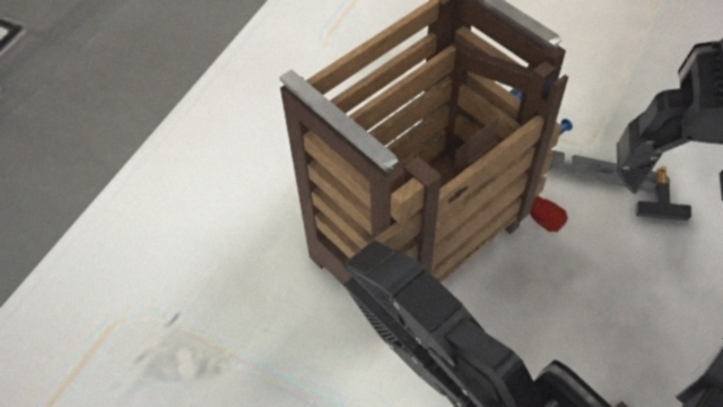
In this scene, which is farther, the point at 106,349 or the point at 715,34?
the point at 715,34

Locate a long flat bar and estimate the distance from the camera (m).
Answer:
[558,164], 0.688 m

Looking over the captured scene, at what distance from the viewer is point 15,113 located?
1779 millimetres

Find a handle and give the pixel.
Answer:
[672,210]

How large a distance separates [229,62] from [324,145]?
0.344m

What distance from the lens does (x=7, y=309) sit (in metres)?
0.628

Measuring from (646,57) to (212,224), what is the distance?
481 mm

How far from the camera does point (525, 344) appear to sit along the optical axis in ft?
1.952

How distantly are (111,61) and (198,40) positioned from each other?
225 millimetres

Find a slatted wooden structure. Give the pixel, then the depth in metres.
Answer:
(334, 153), 0.483 metres

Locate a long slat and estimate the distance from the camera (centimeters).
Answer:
[513,145], 49.0 centimeters

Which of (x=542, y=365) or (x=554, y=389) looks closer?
(x=554, y=389)

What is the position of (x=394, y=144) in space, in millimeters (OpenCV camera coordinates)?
(26, -46, 569)

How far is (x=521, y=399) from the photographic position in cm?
37.3

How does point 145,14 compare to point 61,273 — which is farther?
point 145,14

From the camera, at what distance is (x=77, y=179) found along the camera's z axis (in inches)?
65.28

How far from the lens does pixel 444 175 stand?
0.623 m

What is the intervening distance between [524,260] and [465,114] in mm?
140

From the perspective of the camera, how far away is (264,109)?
2.460ft

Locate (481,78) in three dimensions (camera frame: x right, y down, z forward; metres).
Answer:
(0.092, -0.095, 0.561)

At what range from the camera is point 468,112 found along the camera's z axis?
22.58 inches
